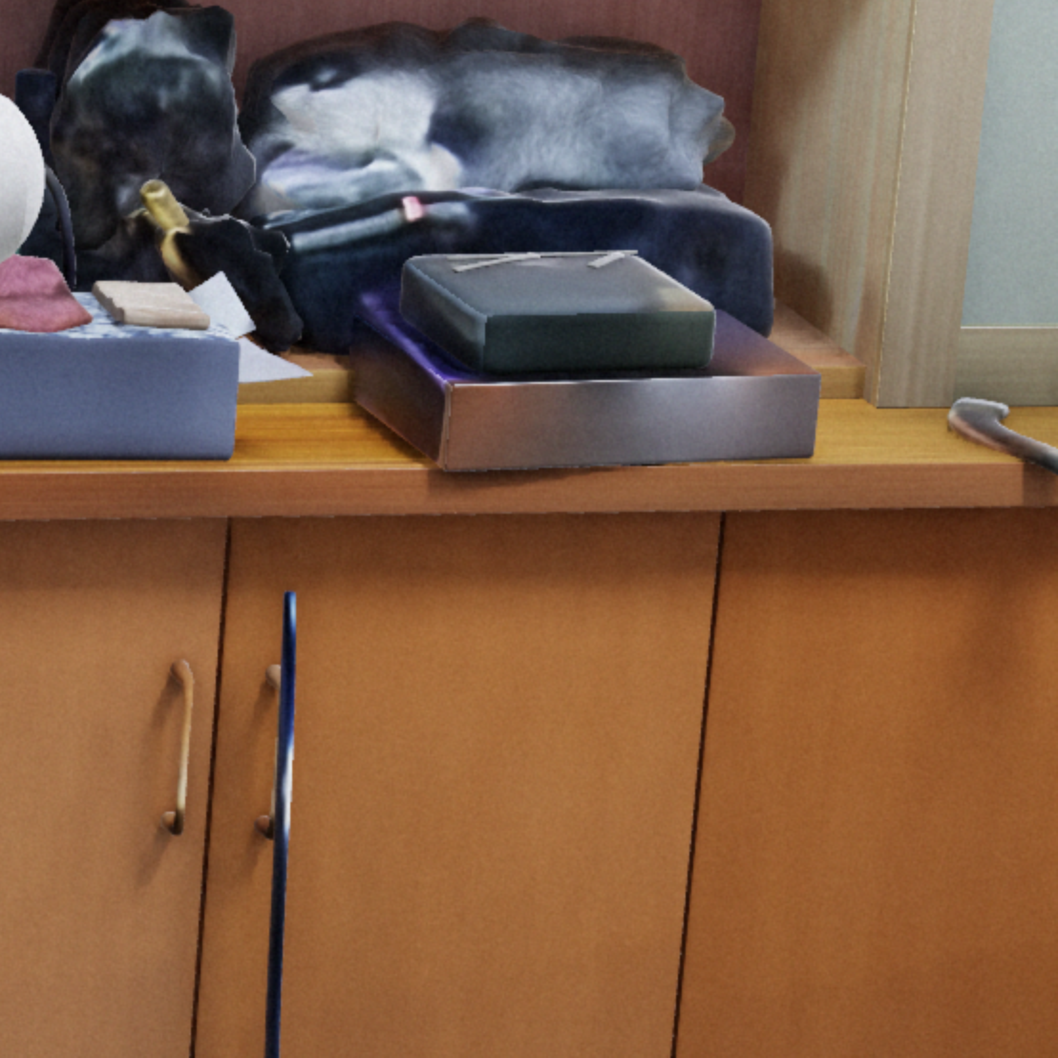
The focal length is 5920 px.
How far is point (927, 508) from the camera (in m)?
4.24
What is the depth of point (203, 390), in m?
4.03
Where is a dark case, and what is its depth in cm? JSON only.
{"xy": [516, 302], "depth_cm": 408.9}
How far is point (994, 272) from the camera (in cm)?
431.7
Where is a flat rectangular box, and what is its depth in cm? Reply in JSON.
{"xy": [486, 413], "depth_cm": 406.5}
